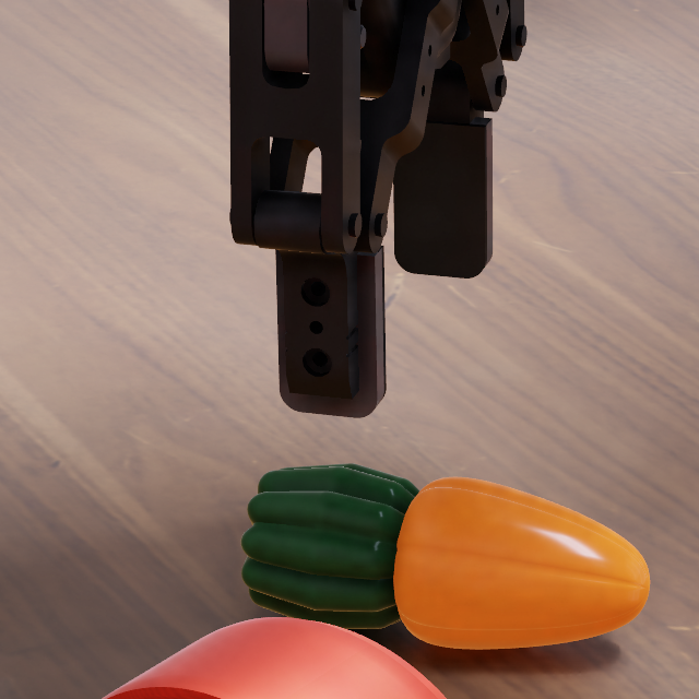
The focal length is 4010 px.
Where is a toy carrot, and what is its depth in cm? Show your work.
Location: (443, 580)
Edge pixels: (252, 524), (647, 597)
Span in pixels = √((647 − 252)² + (597 − 524)²) = 402 px
True span ≈ 9.2 cm
Depth = focal length × true span ÷ span in pixels = 4010 × 9.2 ÷ 402 = 91.8 cm
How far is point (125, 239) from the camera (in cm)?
118.4
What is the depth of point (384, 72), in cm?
84.9
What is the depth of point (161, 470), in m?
1.025
